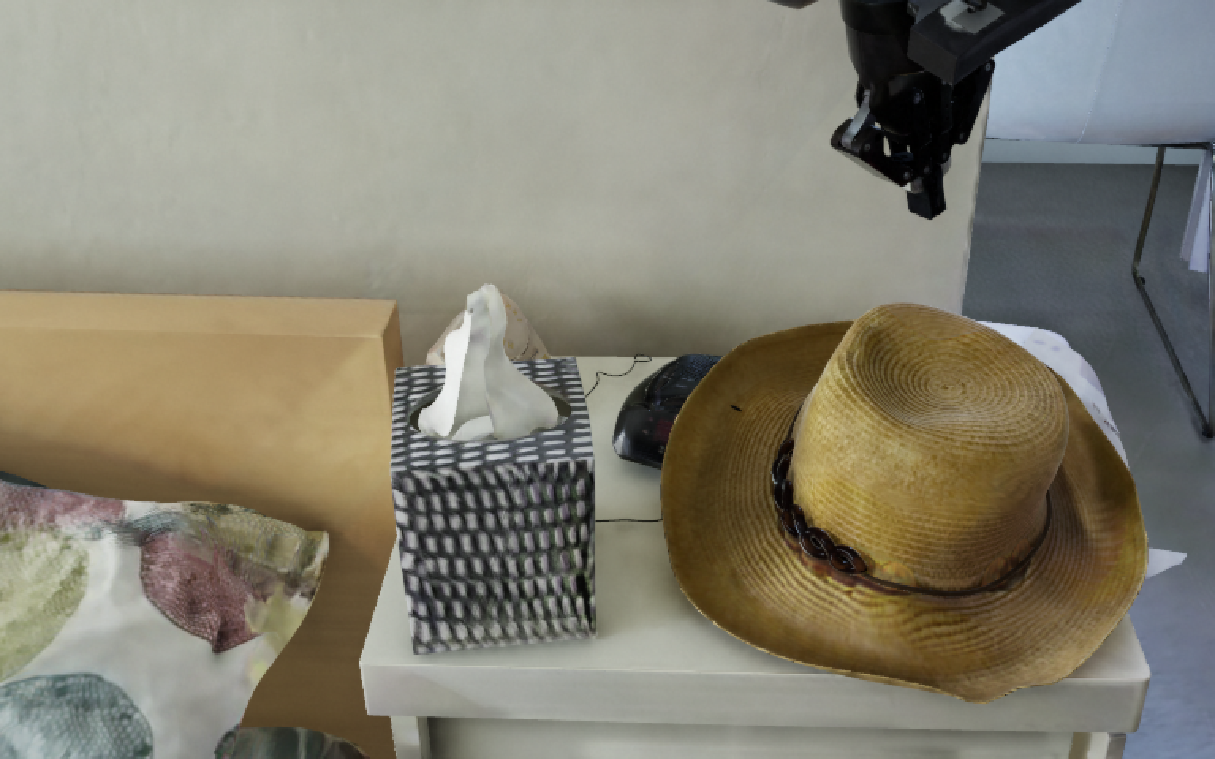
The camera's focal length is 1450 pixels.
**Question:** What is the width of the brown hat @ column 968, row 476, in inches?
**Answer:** 12.0in.

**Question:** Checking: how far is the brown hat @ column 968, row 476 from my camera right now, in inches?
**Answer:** 31.9in.

